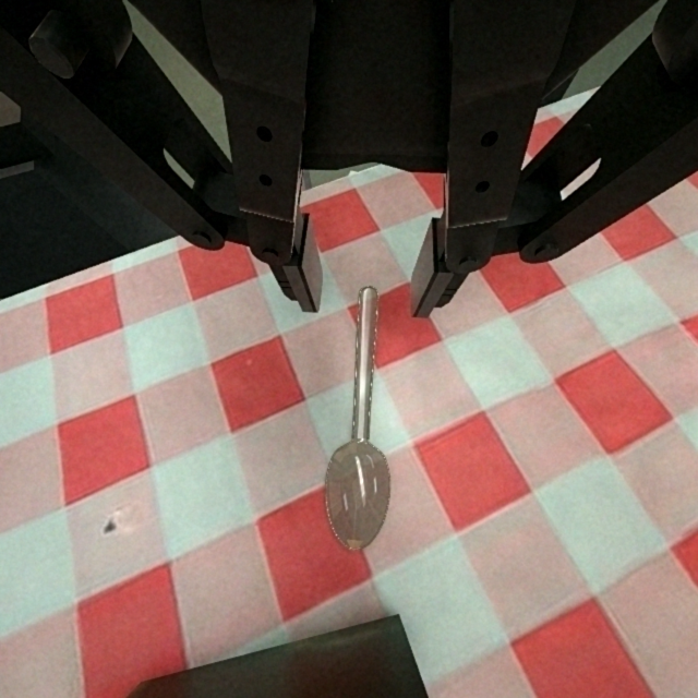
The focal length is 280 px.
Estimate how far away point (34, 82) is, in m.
0.046
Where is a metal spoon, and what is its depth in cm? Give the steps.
Position in the image: (352, 467)
Endpoints: (357, 294), (357, 549)
Apparent size = 549 - 294 = 255 px
Actual size: about 12.1 cm
Depth = focal length * actual size / apparent size = 280 * 12.1 / 255 = 13.3 cm
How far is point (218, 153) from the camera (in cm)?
7.8
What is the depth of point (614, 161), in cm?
5.5
